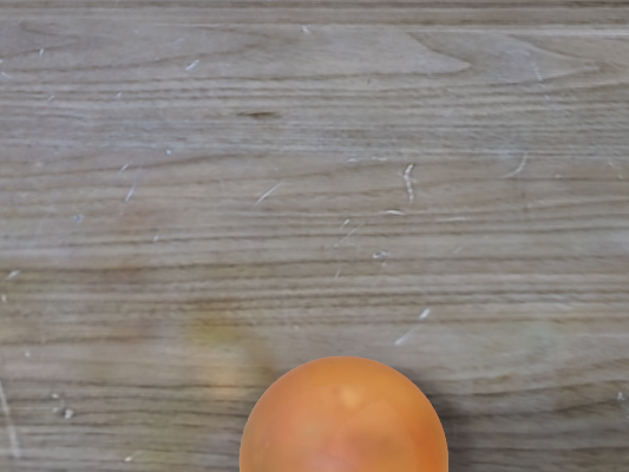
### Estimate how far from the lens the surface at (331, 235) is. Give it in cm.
Approx. 34.1 centimeters.

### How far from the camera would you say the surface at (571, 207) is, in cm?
Approx. 35.3 centimeters.

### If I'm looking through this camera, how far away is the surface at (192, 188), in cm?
Approx. 34.8 centimeters.

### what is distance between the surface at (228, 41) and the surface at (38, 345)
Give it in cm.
Approx. 19.0 centimeters.

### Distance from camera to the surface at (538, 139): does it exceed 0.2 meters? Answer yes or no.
Yes.

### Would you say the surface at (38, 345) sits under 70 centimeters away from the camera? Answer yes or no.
Yes.

